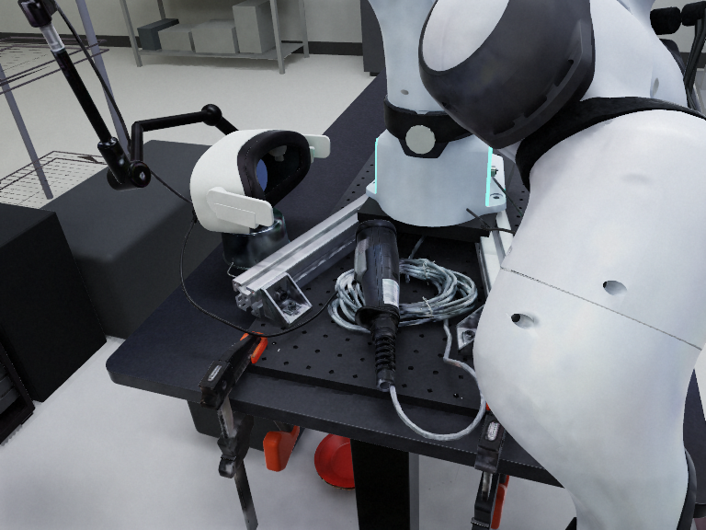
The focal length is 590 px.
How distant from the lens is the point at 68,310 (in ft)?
5.280

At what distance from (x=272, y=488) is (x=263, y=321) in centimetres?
78.5

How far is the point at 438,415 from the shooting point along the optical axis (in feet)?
1.817

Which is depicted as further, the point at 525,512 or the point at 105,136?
the point at 525,512

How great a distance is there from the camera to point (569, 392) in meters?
0.276

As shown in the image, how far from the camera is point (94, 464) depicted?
1401 millimetres

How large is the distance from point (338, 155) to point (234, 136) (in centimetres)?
34.3

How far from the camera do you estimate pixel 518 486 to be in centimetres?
127.9

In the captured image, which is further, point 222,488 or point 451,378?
point 222,488

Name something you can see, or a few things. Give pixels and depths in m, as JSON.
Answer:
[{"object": "grey cable", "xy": [433, 273], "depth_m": 0.691}, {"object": "white vr headset", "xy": [263, 173], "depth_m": 0.797}]

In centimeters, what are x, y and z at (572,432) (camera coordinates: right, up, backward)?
(10.4, -8.0, -27.9)

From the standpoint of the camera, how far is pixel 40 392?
1.563 meters

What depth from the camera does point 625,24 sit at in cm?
32.7

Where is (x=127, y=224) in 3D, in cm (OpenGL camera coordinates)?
(-65.9, 11.7, -171.2)

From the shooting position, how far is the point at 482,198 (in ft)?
2.367

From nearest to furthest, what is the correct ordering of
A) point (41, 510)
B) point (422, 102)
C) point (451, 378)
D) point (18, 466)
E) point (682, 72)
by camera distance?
point (682, 72), point (451, 378), point (422, 102), point (41, 510), point (18, 466)

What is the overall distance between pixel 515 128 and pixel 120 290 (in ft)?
5.003

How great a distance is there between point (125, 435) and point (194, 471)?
0.758 ft
